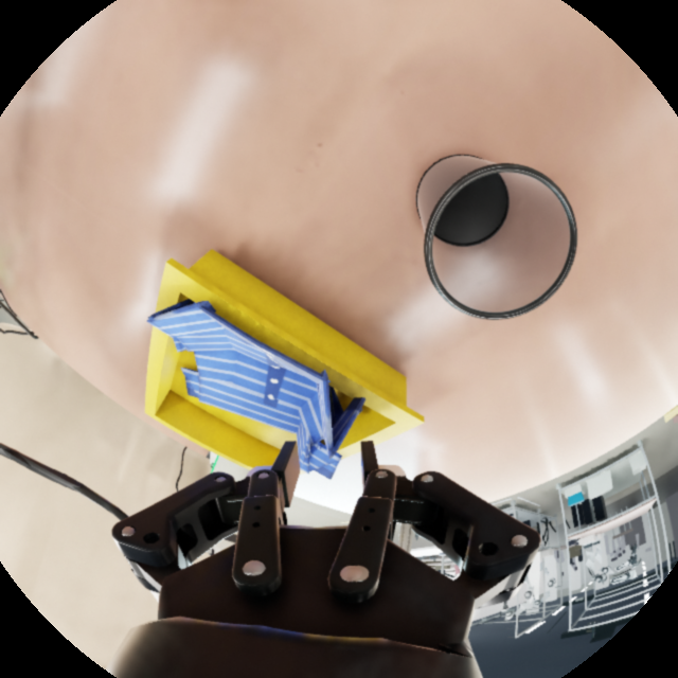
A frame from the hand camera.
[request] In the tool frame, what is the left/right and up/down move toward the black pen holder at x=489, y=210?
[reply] 12.9 cm right, 17.0 cm up
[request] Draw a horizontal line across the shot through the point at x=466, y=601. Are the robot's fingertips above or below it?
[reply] above
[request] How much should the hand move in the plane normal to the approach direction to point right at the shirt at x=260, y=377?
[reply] 10.6 cm left, 0.0 cm up
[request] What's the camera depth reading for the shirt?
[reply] approx. 36.9 cm
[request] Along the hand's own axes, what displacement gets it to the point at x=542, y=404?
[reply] 31.5 cm right, 4.5 cm down, 19.3 cm forward
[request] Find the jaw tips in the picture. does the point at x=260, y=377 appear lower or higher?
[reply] higher
